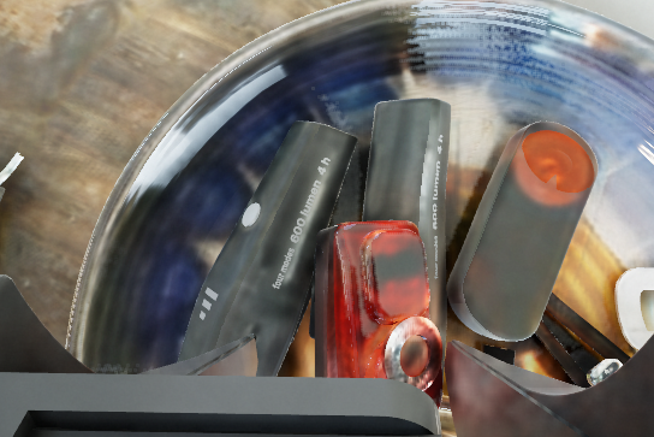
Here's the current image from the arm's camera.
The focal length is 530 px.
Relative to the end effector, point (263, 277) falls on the left.
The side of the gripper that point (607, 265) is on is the right.
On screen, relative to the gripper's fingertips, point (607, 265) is higher.
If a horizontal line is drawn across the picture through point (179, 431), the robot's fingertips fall above it.
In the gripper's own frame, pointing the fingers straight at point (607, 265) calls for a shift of 4.1 inches right and 0.8 inches down.
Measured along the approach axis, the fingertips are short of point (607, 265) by 2.4 inches.
